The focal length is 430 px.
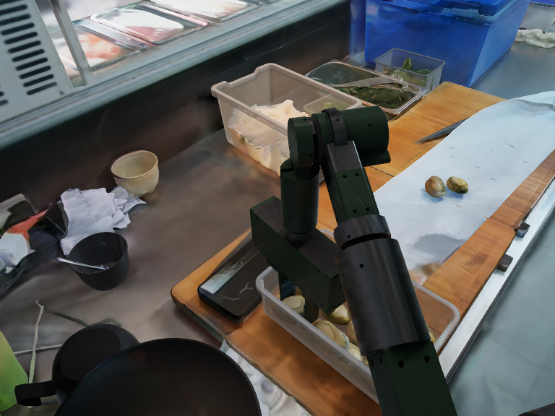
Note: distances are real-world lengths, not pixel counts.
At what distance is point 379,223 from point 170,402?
0.31 metres

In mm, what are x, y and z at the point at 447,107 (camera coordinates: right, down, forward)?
(446, -262, 1134)

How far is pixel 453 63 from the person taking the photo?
125.9 centimetres

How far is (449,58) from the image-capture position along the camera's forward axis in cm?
126.0

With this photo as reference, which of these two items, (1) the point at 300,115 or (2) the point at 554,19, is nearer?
(1) the point at 300,115

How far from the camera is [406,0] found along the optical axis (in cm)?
124.0

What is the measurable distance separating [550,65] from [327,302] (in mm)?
1337

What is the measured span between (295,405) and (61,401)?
0.29 meters

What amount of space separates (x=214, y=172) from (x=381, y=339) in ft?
2.42

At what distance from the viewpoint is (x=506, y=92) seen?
127.1 cm

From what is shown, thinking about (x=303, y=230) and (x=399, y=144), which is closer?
(x=303, y=230)

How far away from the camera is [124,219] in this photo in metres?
0.90

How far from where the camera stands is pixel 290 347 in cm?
62.9

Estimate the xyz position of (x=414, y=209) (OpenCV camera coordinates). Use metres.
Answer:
(0.264, 0.003, 0.834)

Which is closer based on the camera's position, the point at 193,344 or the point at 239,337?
the point at 193,344

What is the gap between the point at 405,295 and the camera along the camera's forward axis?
355 mm

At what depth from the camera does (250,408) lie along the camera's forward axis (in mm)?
442
